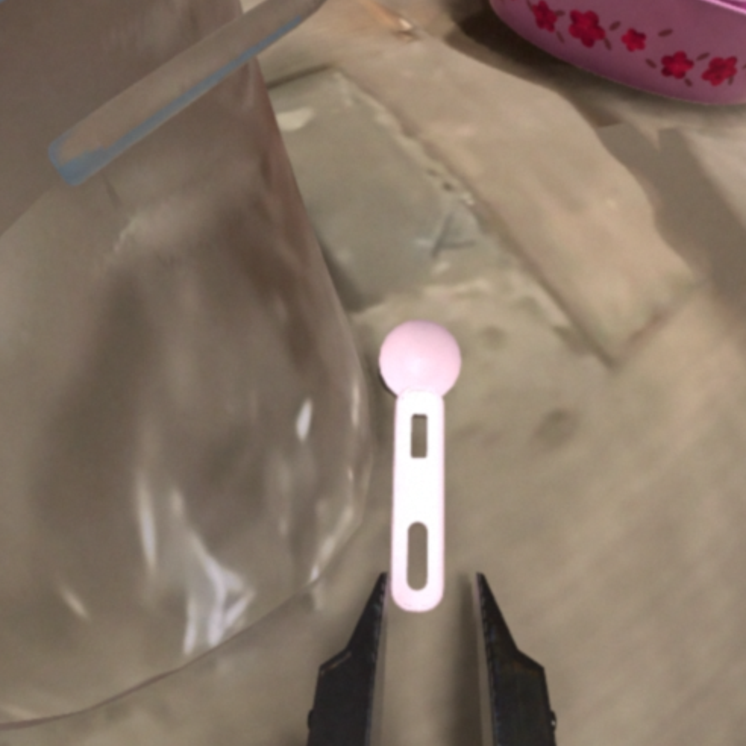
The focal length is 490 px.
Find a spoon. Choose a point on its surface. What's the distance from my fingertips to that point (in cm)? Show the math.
Where the fingertips would meet: pixel (432, 576), depth ≈ 12.1 cm
Spoon: pixel (417, 382), depth ≈ 15.8 cm
Forward = object depth - fingertip depth = 15.8 - 12.1 = 3.7 cm
Right of the fingertips ≈ -0.5 cm
Down from the fingertips ≈ -5.0 cm
Straight-line distance = √(forward² + right² + down²) = √(3.7² + (-0.5)² + (-5.0)²) = 6.2 cm
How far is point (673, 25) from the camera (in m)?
0.18
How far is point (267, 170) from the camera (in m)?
0.07
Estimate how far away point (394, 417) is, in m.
0.15
